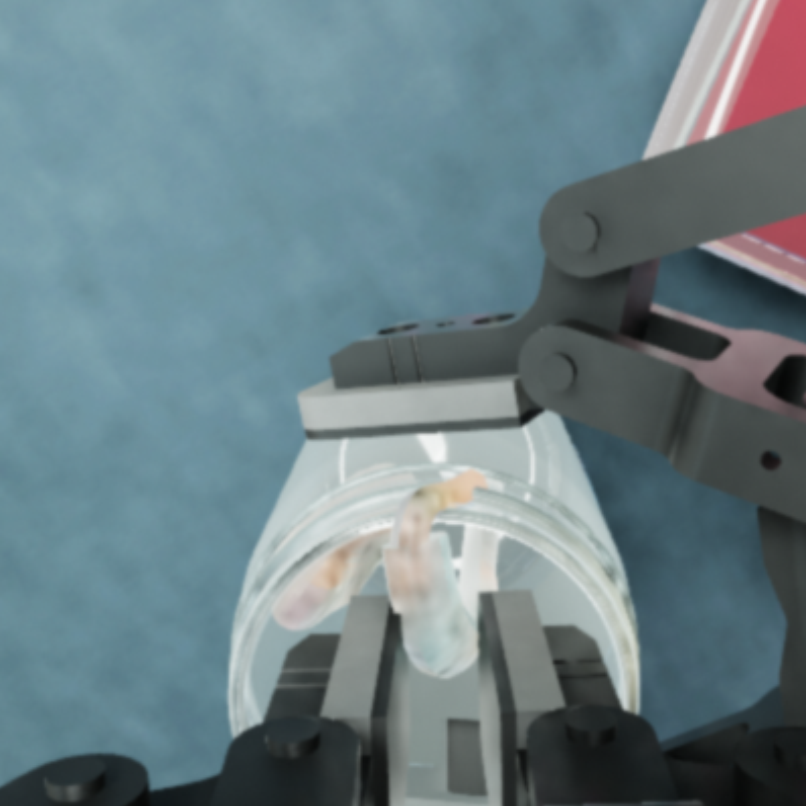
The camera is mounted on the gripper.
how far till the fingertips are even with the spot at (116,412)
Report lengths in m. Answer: 0.116m
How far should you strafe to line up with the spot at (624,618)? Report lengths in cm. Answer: right by 2.4cm
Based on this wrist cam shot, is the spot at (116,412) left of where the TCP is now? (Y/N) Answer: Y
